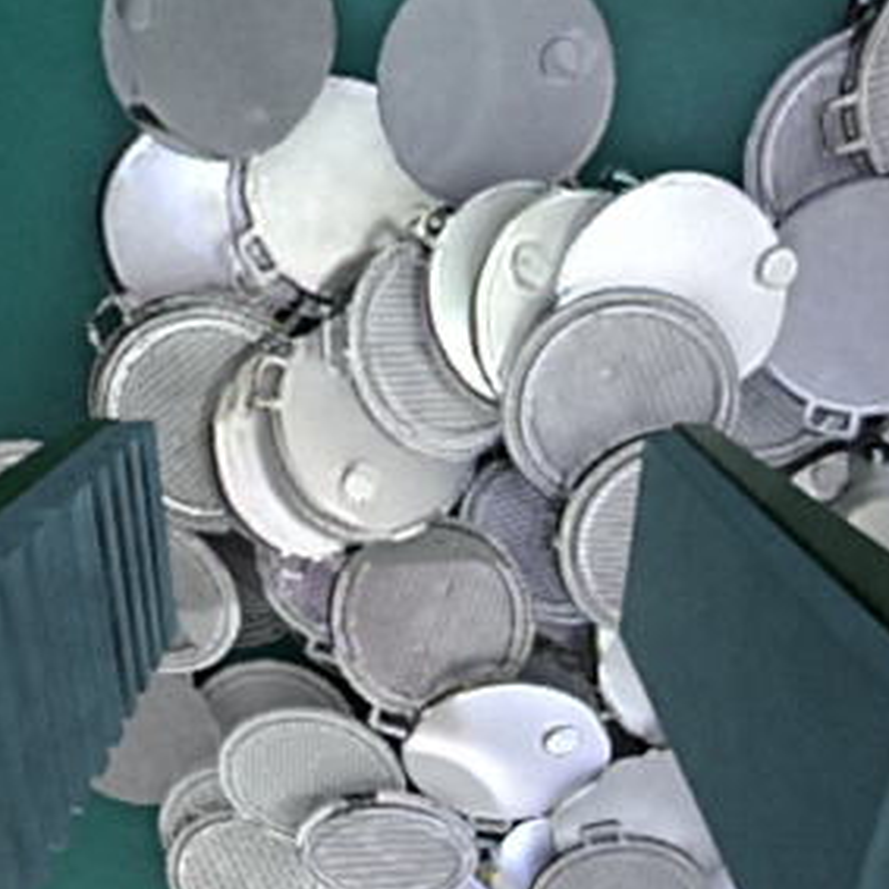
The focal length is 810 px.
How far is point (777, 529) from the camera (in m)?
0.056
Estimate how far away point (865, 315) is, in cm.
14.6
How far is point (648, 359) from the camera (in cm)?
14.3
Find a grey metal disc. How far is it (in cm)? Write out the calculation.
Pixel: (447, 98)
Opposite edges: (377, 94), (612, 57)
Span in pixels = √((612 - 377)² + (94 - 57)²) = 238 px
True span ≈ 4.2 cm
Depth = focal length · true span / span in pixels = 810 · 4.2 / 238 = 14.3 cm
